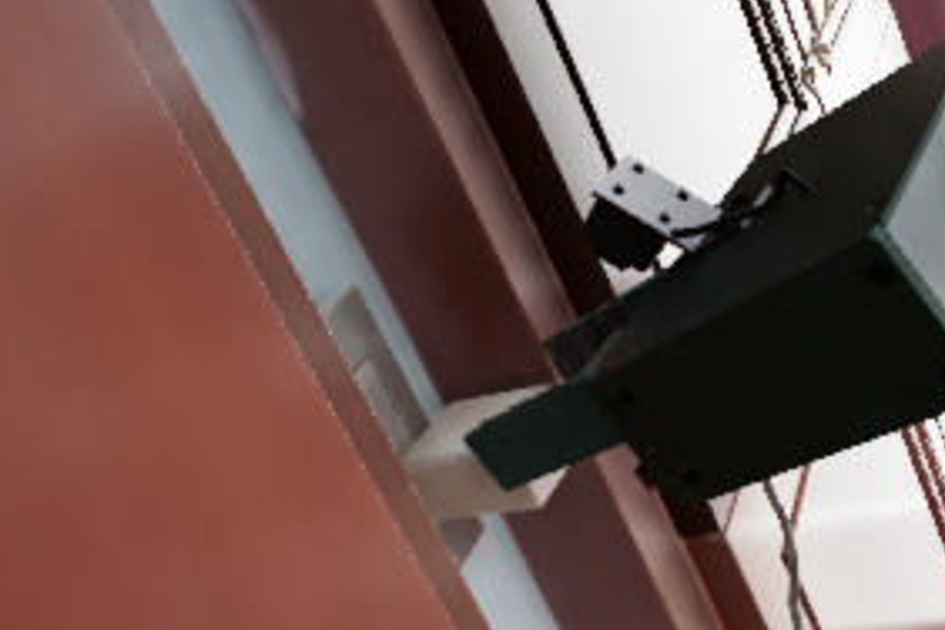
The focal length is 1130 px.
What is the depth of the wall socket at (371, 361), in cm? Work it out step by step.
Physical span ≈ 6.7 cm
Edges: (335, 292), (415, 442)
Span in pixels = √((415 − 335)² + (442 − 292)²) = 170 px
Depth = focal length × physical span / span in pixels = 1130 × 6.7 / 170 = 44.5 cm
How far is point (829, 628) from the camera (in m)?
0.612
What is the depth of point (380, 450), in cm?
33.5
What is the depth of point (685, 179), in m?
0.588
